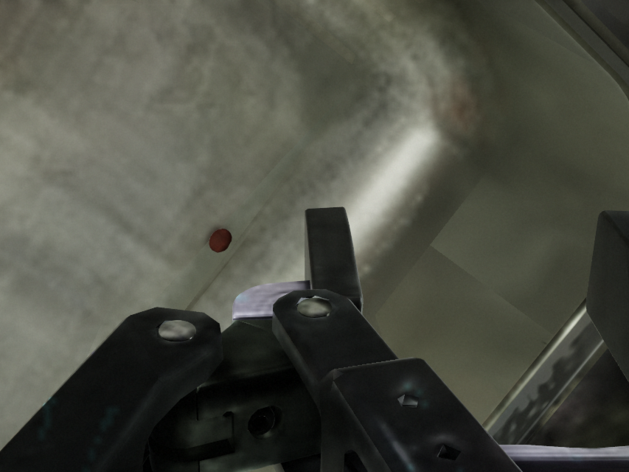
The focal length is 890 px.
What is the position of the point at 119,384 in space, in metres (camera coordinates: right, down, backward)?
(-0.022, 0.017, -0.101)

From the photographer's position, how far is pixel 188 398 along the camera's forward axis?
4.45 inches

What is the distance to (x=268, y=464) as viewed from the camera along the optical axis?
122mm

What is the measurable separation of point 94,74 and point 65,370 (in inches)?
4.56

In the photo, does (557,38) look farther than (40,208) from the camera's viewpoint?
No

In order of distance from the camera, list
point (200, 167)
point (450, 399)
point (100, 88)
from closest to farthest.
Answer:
1. point (450, 399)
2. point (100, 88)
3. point (200, 167)

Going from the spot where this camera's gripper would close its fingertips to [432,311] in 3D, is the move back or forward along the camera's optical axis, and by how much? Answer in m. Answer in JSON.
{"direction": "forward", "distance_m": 0.124}

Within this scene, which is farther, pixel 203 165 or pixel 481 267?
pixel 203 165

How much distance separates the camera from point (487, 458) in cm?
8.5

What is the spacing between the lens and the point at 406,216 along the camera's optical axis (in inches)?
13.03

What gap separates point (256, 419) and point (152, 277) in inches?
8.88

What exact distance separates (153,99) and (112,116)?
0.016m

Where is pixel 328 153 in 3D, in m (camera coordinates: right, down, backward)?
(0.005, -0.032, -0.341)

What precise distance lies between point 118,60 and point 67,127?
0.097 feet

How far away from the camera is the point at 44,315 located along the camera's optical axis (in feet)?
1.097

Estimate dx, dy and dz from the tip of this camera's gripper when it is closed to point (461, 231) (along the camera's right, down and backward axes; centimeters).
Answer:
(2.1, -0.4, -13.5)

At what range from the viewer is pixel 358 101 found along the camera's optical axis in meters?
0.337

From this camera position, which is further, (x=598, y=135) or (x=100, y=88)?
(x=100, y=88)

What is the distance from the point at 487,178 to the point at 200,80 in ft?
0.351

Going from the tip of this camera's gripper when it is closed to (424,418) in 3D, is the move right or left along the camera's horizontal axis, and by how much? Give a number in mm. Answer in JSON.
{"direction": "left", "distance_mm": 18}

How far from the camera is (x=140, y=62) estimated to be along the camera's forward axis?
0.308 meters

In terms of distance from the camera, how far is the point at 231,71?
318mm

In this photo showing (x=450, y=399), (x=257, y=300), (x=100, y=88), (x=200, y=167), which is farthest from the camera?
(x=200, y=167)

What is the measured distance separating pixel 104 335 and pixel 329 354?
250 millimetres

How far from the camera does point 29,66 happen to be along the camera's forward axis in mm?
299

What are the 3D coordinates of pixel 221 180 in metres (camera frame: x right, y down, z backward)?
(-0.035, -0.021, -0.333)

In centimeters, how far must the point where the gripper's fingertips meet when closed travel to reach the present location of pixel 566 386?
8.0
